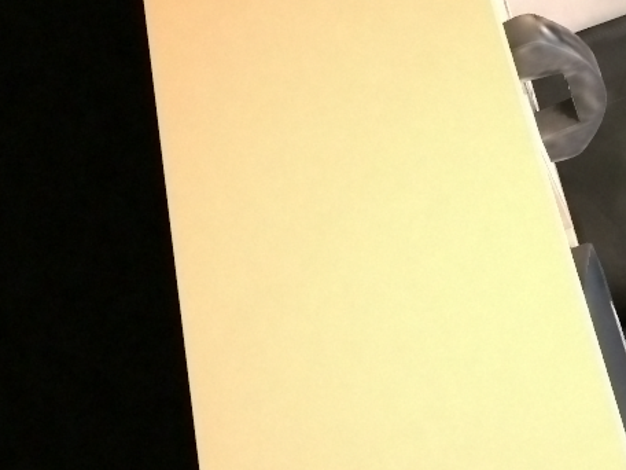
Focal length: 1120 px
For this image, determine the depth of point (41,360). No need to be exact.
157 cm.
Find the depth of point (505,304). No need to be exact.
33 cm.
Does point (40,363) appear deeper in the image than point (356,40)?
Yes.
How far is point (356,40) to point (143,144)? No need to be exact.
129 cm.
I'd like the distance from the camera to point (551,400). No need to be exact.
32 cm.
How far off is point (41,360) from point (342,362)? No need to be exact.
129 cm.
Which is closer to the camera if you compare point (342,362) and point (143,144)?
Point (342,362).
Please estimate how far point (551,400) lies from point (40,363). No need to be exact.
134 cm.
